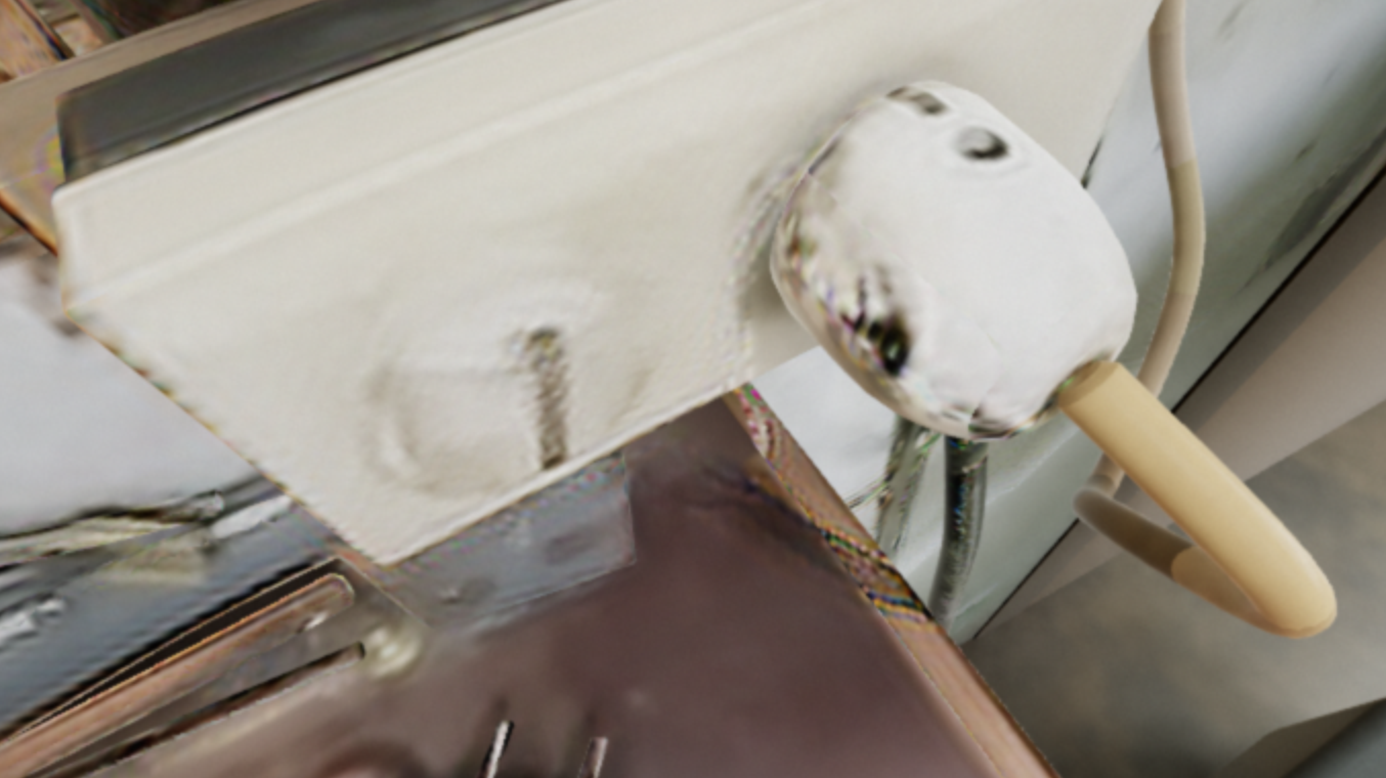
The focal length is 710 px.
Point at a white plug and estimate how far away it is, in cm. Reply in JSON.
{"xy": [969, 347], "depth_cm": 7.2}
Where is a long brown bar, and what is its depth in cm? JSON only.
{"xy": [326, 592], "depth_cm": 16.3}
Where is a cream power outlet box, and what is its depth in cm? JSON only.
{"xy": [295, 191], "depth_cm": 6.3}
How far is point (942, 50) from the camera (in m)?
0.087
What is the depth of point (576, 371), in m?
0.096
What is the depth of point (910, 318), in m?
0.074
